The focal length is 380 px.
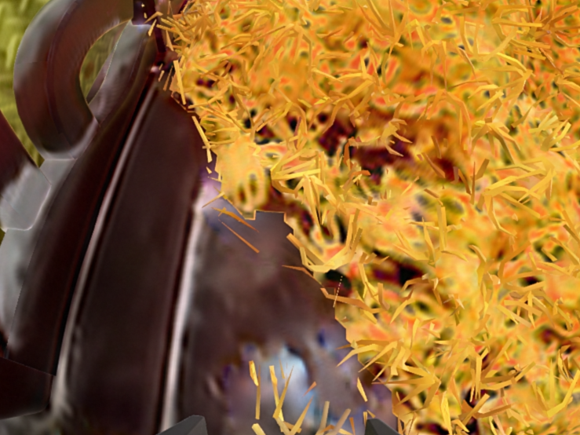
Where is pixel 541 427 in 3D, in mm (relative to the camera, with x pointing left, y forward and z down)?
(-90, 103, 79)

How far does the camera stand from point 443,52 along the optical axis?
125 millimetres

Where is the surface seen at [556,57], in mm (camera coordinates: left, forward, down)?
(-114, 125, -67)

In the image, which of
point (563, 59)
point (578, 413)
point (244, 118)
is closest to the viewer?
point (578, 413)

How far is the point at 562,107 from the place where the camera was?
0.417ft

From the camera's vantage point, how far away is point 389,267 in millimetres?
136

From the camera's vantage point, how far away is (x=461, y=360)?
0.353ft

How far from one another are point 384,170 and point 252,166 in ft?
0.187

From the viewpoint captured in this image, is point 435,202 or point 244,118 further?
point 244,118

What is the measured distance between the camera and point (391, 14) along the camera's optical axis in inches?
4.94

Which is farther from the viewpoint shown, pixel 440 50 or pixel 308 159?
pixel 308 159

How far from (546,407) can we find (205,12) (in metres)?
0.223

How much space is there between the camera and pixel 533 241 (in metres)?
0.114

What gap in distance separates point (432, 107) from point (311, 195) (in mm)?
55

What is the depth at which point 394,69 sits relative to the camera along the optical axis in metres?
0.142

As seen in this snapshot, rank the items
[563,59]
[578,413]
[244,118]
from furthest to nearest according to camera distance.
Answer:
[244,118]
[563,59]
[578,413]

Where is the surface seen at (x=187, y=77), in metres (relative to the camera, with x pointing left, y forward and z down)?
(0.053, 0.180, -0.071)

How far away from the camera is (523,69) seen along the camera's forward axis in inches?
4.44

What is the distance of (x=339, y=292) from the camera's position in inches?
5.51

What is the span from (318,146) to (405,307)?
82mm

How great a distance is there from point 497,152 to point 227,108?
126mm

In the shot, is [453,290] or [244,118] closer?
[453,290]

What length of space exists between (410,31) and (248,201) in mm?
94
